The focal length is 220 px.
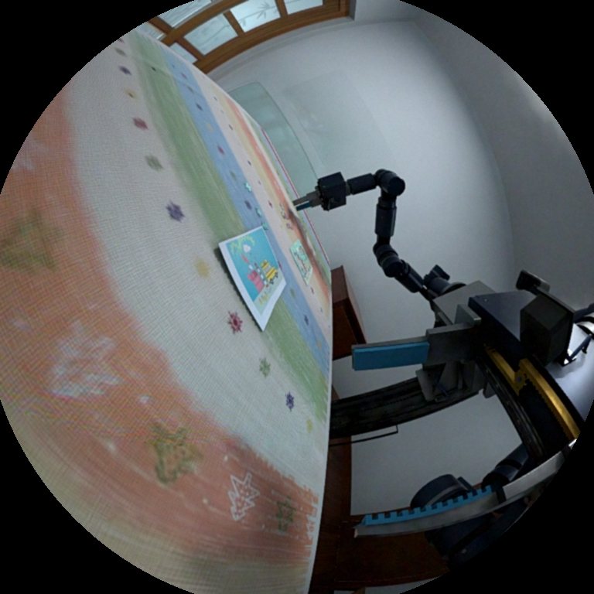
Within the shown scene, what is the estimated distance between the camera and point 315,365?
371 mm

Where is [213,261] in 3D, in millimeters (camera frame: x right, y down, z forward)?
(-83, -35, 203)

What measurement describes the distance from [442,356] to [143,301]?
20.0 centimetres

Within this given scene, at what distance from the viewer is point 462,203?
4.953ft

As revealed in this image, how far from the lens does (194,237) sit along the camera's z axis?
0.184 m

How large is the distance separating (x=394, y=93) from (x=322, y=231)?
1.564 metres

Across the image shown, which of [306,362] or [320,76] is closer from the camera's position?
[306,362]

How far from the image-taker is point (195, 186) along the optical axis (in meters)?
0.207

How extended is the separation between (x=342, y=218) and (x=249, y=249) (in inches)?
66.57

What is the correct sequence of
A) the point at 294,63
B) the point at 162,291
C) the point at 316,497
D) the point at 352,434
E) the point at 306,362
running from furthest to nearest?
the point at 294,63, the point at 352,434, the point at 306,362, the point at 316,497, the point at 162,291

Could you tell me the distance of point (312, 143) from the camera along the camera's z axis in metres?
1.537

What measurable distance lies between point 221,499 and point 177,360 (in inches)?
4.12

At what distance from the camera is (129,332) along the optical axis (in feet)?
0.320

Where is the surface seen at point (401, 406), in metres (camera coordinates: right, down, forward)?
(0.368, 0.384, 0.631)

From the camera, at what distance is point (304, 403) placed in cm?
27.5

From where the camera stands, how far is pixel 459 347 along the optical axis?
0.376 ft

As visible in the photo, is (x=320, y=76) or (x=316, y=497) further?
(x=320, y=76)
